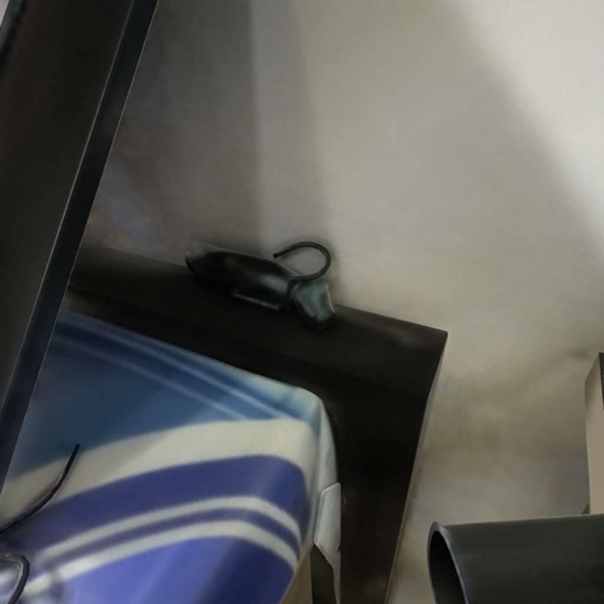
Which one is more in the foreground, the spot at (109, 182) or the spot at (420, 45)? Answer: the spot at (420, 45)
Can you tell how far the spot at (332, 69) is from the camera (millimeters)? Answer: 303mm
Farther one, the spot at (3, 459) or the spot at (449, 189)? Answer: the spot at (449, 189)
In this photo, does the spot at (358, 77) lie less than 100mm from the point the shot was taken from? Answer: no
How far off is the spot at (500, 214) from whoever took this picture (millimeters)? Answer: 299mm
